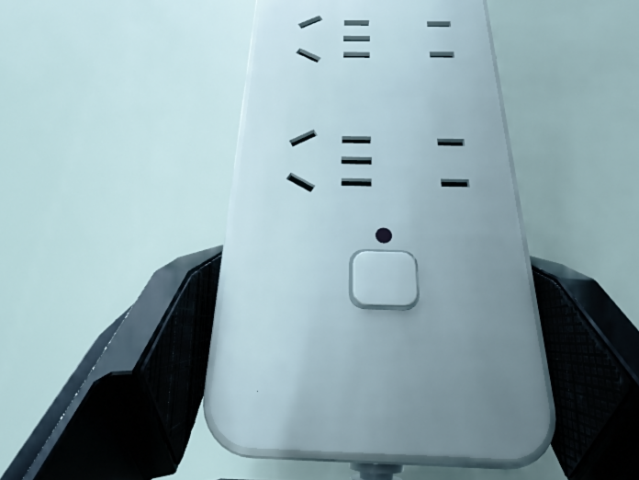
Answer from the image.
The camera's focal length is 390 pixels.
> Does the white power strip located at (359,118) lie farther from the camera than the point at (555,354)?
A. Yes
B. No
A
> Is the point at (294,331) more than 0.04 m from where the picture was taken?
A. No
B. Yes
B
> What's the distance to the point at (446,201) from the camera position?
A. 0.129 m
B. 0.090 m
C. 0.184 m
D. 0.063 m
B
